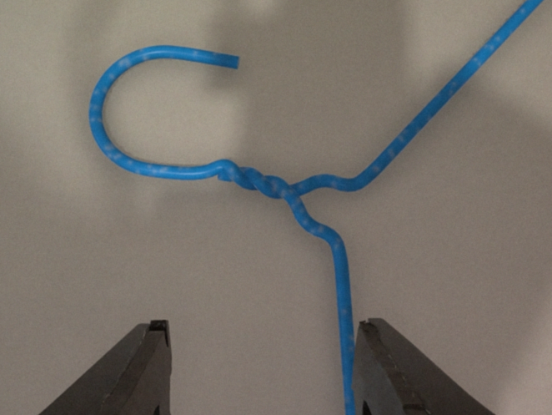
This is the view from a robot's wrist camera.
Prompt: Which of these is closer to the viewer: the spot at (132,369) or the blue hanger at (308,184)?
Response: the spot at (132,369)

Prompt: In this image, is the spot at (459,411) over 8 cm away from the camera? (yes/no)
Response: no

